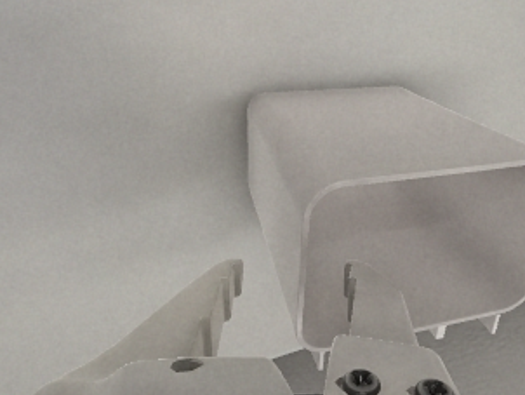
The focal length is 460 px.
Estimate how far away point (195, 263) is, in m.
0.245
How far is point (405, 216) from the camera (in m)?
0.222
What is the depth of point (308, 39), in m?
0.211
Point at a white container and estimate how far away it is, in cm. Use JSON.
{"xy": [353, 190], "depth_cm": 24.2}
